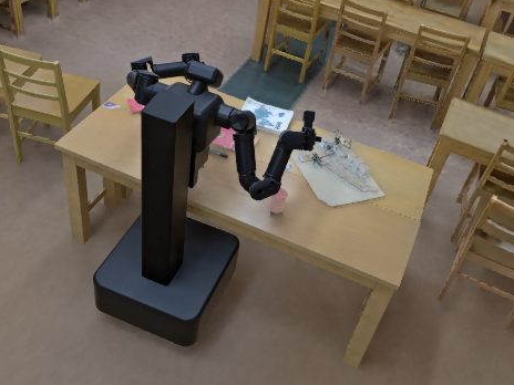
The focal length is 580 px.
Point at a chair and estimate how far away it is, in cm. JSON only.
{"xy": [45, 92], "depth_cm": 362.8}
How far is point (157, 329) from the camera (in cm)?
284.2
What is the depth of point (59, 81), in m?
3.254
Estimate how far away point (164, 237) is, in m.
2.612
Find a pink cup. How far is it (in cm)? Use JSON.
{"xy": [281, 197], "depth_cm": 272.8}
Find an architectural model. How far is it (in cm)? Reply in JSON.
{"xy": [347, 181], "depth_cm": 295.0}
